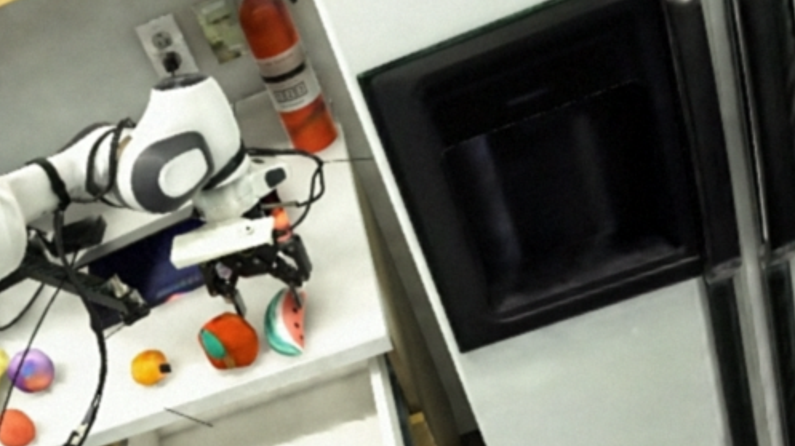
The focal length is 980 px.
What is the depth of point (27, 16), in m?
1.640
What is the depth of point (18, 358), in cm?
143.8
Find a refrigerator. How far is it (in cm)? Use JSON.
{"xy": [557, 318], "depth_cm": 106.3}
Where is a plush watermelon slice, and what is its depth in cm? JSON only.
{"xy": [275, 317], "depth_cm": 131.0}
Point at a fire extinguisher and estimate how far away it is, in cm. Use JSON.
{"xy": [291, 64], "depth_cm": 160.5}
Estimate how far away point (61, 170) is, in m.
1.167
